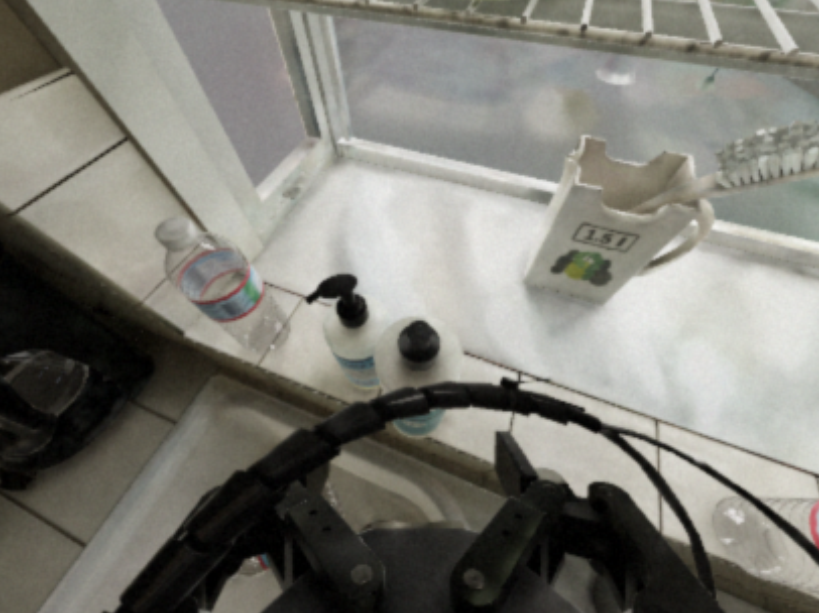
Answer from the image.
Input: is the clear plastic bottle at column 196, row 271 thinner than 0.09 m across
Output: Yep.
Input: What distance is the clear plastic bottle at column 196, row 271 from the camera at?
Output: Approximately 0.264 m.
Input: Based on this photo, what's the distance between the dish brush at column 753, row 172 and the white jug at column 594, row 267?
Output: Approximately 0.159 m.
